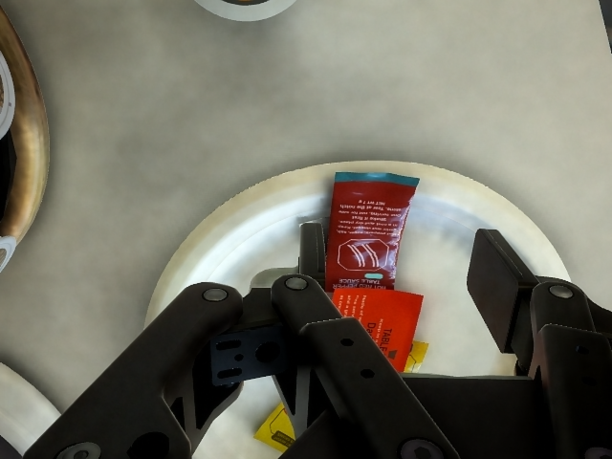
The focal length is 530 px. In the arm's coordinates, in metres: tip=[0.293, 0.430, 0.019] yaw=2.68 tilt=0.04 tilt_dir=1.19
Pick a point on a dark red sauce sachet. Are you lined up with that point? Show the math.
Dark red sauce sachet: at (360, 201)
Spot straight below the gripper: (375, 185)
Error right in the picture ≈ -0.006 m
Error up in the picture ≈ -0.008 m
Picture right, in the arm's axes = (cos(yaw), sin(yaw)) = (cos(2.68), sin(2.68)) = (-0.895, 0.445)
Picture up, in the arm's axes = (-sin(yaw), cos(yaw)) = (-0.445, -0.895)
Move = error right × picture right + error up × picture up = -0.006 × (-0.895, 0.445) + (-0.008) × (-0.445, -0.895) = (0.009, 0.004) m
Target = tip + move = (0.293, 0.430) + (0.009, 0.004) = (0.302, 0.434) m
Length of the move = √(0.009² + 0.004²) = 0.010 m
Lined up (within 0.02 m)? 0.010 < 0.02, so yes
